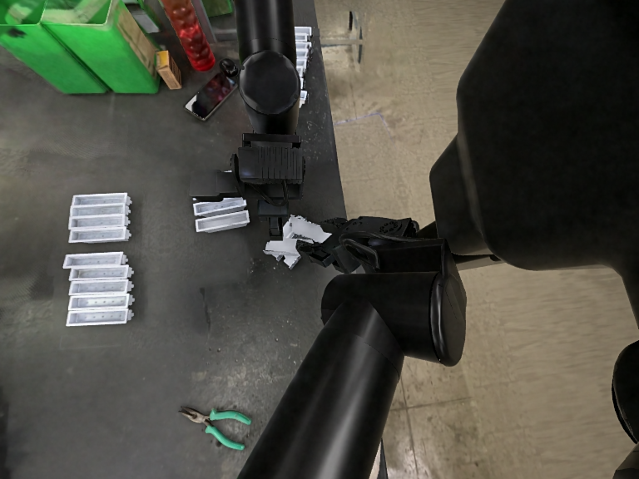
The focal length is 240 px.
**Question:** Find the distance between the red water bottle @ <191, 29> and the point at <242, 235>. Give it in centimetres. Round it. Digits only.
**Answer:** 58

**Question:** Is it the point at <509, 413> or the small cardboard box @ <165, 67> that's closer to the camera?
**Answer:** small cardboard box @ <165, 67>

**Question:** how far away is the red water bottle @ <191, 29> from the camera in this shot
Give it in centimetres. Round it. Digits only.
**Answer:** 66

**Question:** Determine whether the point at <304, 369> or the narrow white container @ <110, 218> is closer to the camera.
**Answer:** point at <304, 369>

